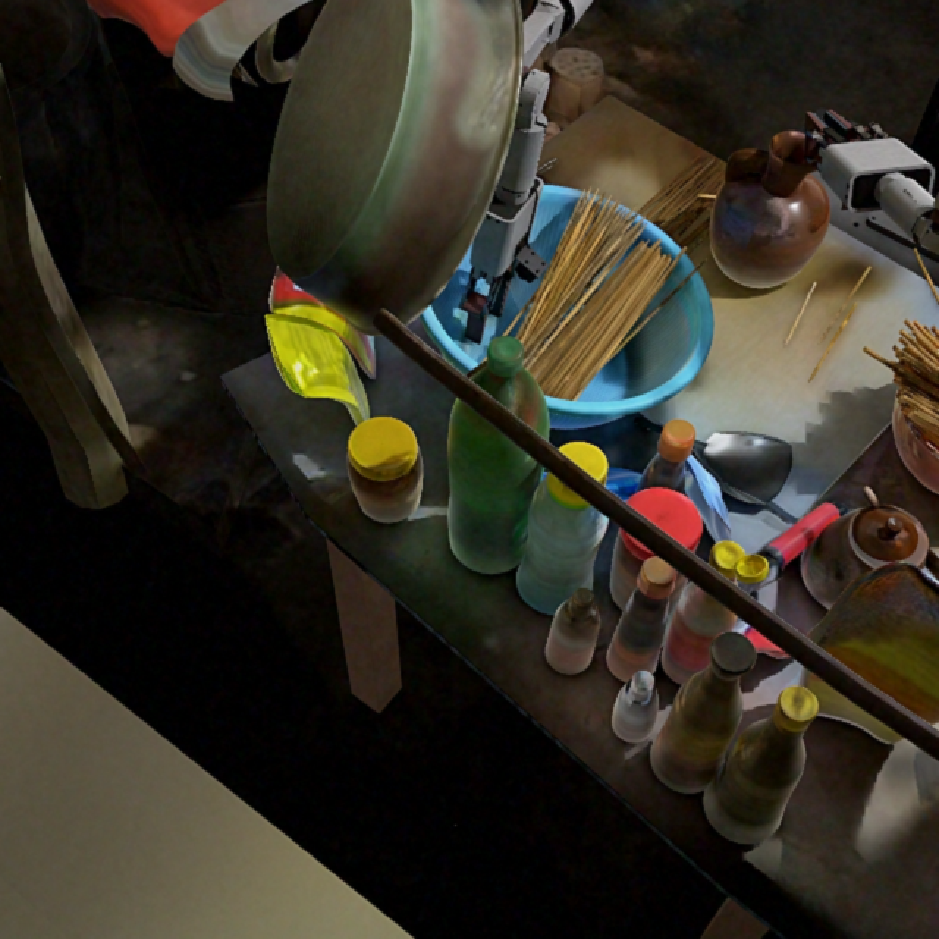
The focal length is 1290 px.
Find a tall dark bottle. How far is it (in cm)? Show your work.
Pixel: (746, 809)
Endpoints: (722, 764), (789, 797)
Size in the image = sqrt((789 - 722)^2 + (797 - 764)^2) = 75 px
Physical size: about 6.6 cm
Depth = focal length * physical size / size in the image = 1290 * 6.6 / 75 = 113.5 cm
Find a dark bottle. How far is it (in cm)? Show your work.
Pixel: (707, 737)
Endpoints: (676, 696), (737, 727)
Size in the image = sqrt((737 - 676)^2 + (727 - 696)^2) = 68 px
Physical size: about 6.0 cm
Depth = focal length * physical size / size in the image = 1290 * 6.0 / 68 = 113.8 cm
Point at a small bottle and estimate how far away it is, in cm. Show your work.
Pixel: (636, 719)
Endpoints: (614, 702), (657, 709)
Size in the image = sqrt((657 - 614)^2 + (709 - 702)^2) = 44 px
Physical size: about 4.1 cm
Depth = focal length * physical size / size in the image = 1290 * 4.1 / 44 = 120.2 cm
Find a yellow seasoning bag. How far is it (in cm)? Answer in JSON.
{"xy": [327, 371], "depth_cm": 140.9}
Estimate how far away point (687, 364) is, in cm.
140.0
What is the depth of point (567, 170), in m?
1.71
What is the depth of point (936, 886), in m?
1.22
